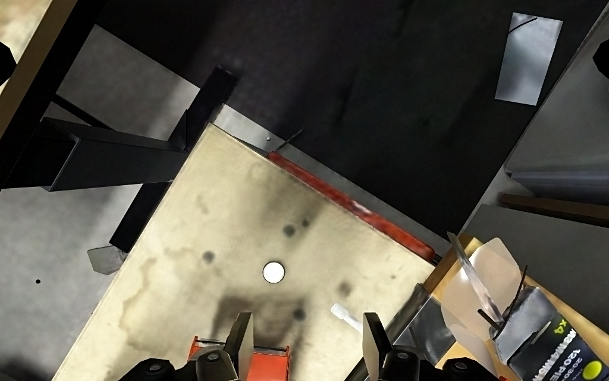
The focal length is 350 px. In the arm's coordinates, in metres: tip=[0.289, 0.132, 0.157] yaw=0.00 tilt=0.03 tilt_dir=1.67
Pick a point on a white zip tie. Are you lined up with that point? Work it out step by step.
White zip tie: pixel (344, 314)
Where the gripper would land: (306, 282)
Error right in the image ≈ 0.024 m
Error up in the image ≈ -0.014 m
Image right, in the arm's axes = (cos(yaw), sin(yaw)) = (cos(0.00), sin(0.00)) = (1.000, 0.000)
Image up, in the arm's axes = (-sin(yaw), cos(yaw)) = (0.000, 1.000)
Move = error right × image right + error up × image up = 0.024 × (1.000, 0.000) + (-0.014) × (0.000, 1.000) = (0.024, -0.014) m
Target = tip + move = (0.289, 0.132) + (0.024, -0.014) = (0.313, 0.118) m
Distance to move = √(0.024² + (-0.014)²) = 0.028 m
Lined up (within 0.02 m)? 0.028 ≥ 0.02, so no
